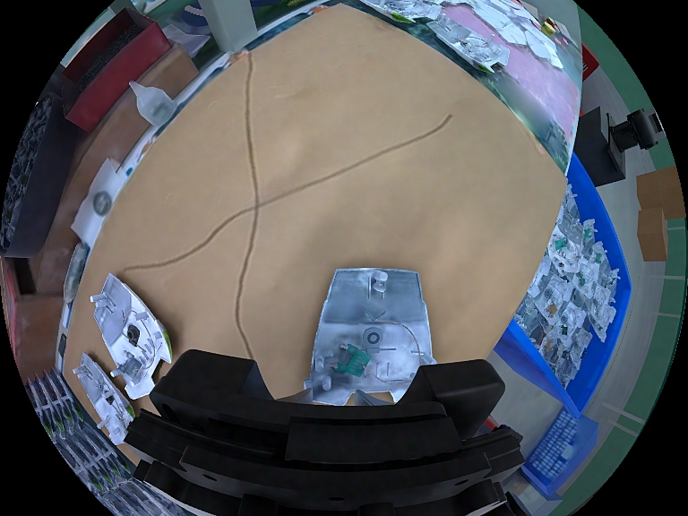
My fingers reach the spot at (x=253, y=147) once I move 0.069 m left, 0.164 m up and 0.094 m forward.
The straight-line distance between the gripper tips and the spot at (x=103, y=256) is 0.269 m.
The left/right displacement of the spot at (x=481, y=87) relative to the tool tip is 0.174 m right.
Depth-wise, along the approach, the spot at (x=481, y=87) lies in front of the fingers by 0.145 m.
